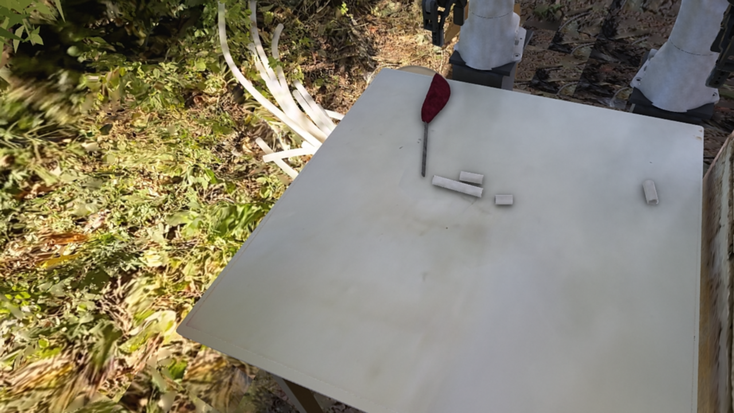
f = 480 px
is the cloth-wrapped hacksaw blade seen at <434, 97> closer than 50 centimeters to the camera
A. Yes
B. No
B. No
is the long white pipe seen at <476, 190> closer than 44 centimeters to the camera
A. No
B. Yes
A. No
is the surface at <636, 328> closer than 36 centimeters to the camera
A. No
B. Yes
A. No
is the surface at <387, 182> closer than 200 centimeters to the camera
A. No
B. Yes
B. Yes
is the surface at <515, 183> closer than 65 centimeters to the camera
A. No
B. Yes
A. No
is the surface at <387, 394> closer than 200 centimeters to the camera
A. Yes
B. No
A. Yes
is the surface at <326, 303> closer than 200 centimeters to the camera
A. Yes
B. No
A. Yes
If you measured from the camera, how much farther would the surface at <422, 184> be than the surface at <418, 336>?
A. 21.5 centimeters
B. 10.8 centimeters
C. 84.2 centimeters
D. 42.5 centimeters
A. 21.5 centimeters
